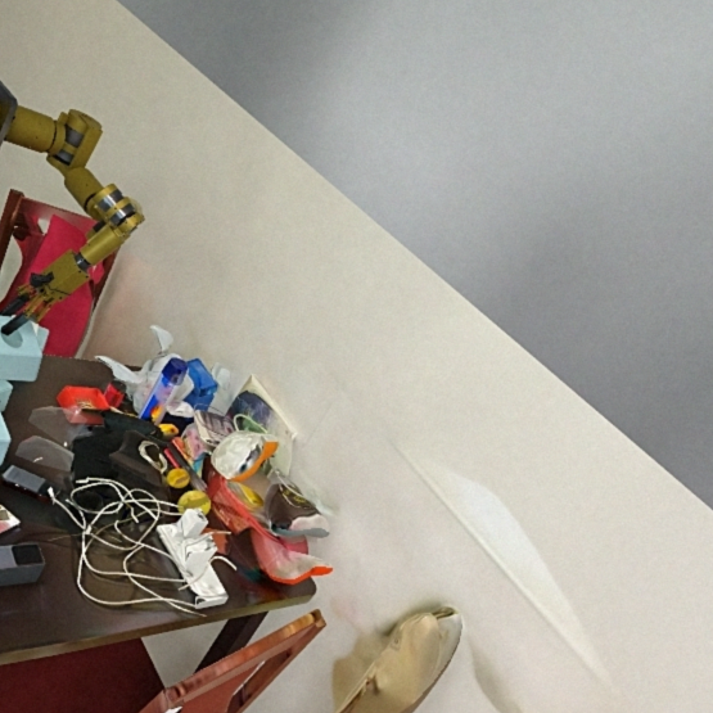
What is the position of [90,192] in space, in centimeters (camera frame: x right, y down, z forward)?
(-72.0, -44.4, 196.6)

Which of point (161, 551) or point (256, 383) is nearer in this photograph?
point (161, 551)

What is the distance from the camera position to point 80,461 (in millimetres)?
1761

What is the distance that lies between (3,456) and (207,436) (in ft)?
1.599

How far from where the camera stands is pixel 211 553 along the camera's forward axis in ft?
5.312

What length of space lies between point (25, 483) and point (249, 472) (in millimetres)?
508

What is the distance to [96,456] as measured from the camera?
1808 millimetres

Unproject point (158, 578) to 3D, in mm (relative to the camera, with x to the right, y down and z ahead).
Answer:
(-423, 473, 1564)

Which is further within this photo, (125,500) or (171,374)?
(171,374)

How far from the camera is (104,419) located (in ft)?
6.253

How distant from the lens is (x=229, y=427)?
199.7 centimetres

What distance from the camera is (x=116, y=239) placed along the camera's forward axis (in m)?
1.683

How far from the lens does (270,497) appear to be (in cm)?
181.5

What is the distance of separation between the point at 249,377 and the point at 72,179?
2.386ft

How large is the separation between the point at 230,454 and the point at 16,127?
3.345 ft

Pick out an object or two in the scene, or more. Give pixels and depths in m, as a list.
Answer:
- bag [285, 568]: 1.705 m
- white power strip [175, 544]: 1.661 m
- dark grey speaker [25, 559]: 1.379 m

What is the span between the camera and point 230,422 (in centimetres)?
202.7

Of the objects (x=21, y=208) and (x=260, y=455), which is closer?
(x=260, y=455)
